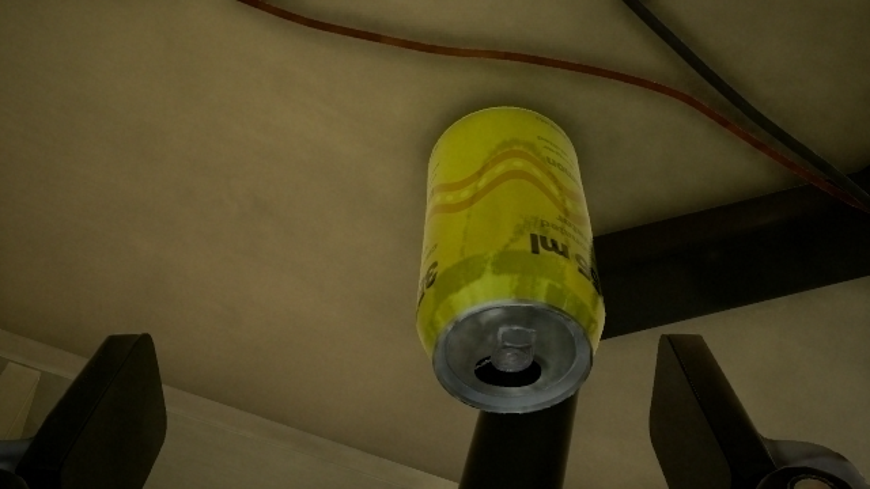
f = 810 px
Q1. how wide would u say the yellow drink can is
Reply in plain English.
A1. In reality, the yellow drink can is 6.2 centimetres wide.

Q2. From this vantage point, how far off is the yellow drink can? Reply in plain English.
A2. The camera's distance to the yellow drink can comes out to 29.7 centimetres.

